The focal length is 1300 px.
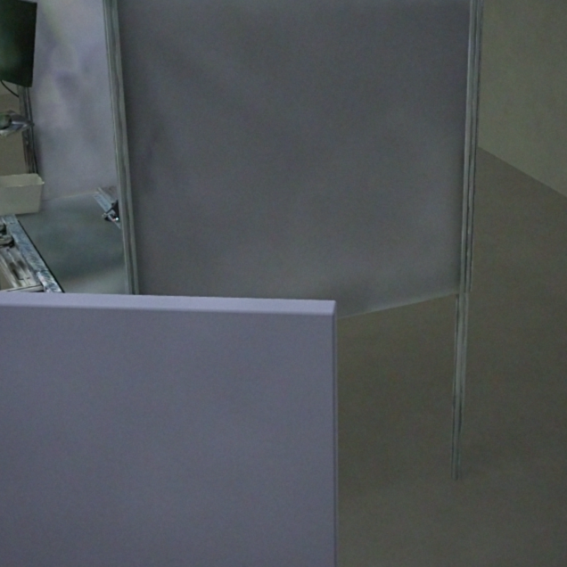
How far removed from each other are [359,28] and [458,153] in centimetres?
52.1

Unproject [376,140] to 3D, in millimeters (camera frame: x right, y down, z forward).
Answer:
(265, -408, 3696)

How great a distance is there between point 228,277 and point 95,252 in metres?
0.704

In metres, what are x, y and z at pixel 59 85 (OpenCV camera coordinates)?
(-0.790, -0.699, 4.572)

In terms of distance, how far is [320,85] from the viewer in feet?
11.681

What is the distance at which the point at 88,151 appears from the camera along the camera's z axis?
470.7 centimetres

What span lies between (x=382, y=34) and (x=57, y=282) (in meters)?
1.323

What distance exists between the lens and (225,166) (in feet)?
11.618

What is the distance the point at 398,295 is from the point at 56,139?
4.818ft

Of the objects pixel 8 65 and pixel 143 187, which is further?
pixel 8 65

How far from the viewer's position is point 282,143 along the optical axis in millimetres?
3583

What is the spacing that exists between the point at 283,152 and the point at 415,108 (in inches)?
16.41

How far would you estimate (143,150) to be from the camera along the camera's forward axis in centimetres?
342.9

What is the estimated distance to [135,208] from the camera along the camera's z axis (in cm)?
348.3

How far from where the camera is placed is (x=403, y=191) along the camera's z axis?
12.456 feet

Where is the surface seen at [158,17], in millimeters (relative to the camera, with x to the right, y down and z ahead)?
(-319, -679, 3308)

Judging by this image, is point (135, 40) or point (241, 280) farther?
point (241, 280)

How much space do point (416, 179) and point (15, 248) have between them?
1379mm

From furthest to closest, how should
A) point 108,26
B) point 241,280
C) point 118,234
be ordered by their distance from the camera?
point 118,234 → point 241,280 → point 108,26

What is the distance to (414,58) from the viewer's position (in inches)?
143.47

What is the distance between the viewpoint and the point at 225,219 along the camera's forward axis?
11.823 feet

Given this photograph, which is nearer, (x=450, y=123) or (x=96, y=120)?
(x=450, y=123)

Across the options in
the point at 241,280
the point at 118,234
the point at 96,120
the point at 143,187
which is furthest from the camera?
the point at 96,120
